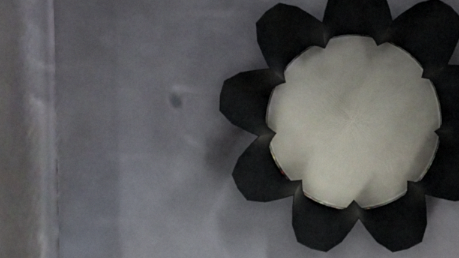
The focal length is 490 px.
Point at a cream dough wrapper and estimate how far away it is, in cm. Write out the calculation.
Pixel: (377, 116)
Edges: (265, 122), (441, 122)
Apparent size = 441 − 265 = 176 px
Actual size ≈ 4.6 cm
Distance = focal length × actual size ÷ apparent size = 490 × 4.6 ÷ 176 = 12.8 cm
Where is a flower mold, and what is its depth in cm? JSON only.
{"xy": [440, 27], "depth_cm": 12.0}
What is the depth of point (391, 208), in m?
0.128
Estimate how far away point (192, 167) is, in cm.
14.2
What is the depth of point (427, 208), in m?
0.138
